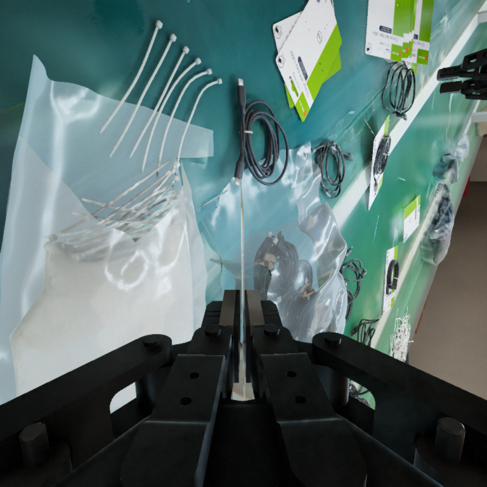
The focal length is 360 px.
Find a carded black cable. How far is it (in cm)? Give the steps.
Location: (391, 288)
Opposite edges: (389, 308), (393, 247)
Span in pixels = sqrt((393 - 389)**2 + (308 - 247)**2) = 61 px
Actual span ~ 17.8 cm
Depth = focal length * actual span / span in pixels = 360 * 17.8 / 61 = 105.0 cm
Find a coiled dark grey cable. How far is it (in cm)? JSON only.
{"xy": [246, 131], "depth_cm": 39.2}
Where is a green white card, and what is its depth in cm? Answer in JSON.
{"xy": [426, 26], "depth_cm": 73.2}
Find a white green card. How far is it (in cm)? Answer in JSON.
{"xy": [390, 30], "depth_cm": 67.7}
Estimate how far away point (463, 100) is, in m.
1.652
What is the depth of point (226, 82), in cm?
37.8
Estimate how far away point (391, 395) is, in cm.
8.8
